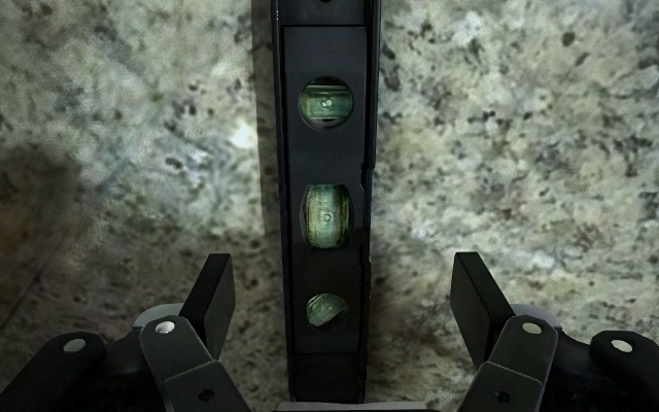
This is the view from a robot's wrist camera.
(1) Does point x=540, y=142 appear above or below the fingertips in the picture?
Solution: above
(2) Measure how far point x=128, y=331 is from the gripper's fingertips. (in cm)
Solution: 12.9
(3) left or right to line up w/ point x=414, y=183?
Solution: right
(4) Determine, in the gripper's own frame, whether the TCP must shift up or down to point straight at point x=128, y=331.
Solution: down
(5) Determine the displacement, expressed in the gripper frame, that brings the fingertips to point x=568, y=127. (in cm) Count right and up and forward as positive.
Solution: 9.6, 3.9, 4.8
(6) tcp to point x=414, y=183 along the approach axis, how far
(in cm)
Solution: 4.6
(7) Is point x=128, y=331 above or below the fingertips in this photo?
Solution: below
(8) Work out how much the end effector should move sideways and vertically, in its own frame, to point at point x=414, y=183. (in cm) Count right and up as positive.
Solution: 3.3, 1.4
